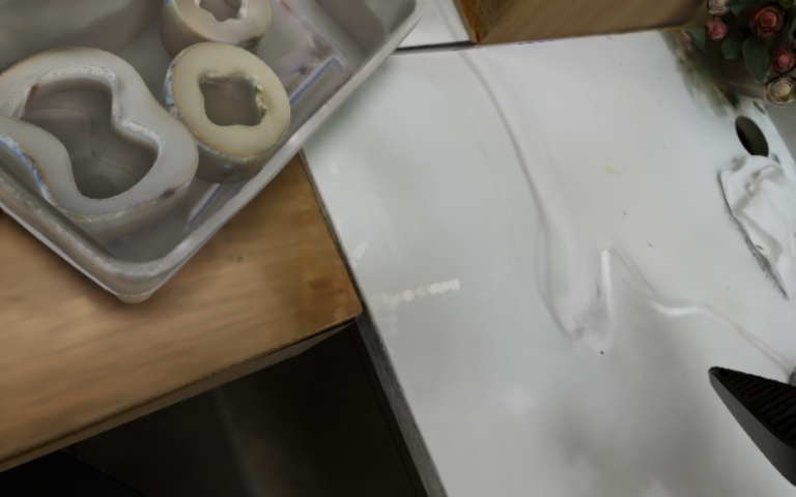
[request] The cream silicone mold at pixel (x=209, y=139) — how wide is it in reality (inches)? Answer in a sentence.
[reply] The physical width of the cream silicone mold at pixel (x=209, y=139) comes out to 2.6 inches.
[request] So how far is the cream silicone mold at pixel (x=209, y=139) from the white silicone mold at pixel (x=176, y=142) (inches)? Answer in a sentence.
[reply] Measured point to point, the cream silicone mold at pixel (x=209, y=139) and the white silicone mold at pixel (x=176, y=142) are 0.7 inches apart.
